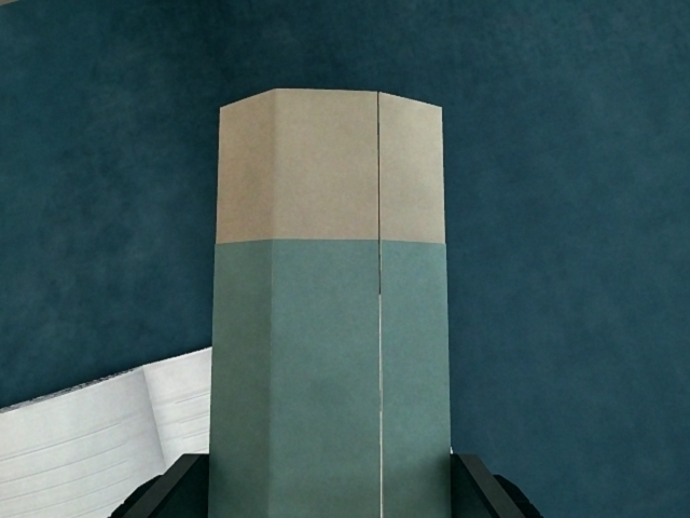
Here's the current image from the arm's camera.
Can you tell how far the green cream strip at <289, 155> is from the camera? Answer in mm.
Around 87 mm.

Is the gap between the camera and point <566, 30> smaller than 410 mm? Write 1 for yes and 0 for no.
1

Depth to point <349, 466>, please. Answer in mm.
Around 82 mm.

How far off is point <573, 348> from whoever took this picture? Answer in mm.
Around 187 mm.

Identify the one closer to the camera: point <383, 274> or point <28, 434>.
Point <383, 274>.

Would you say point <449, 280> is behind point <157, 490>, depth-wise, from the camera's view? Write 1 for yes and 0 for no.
1

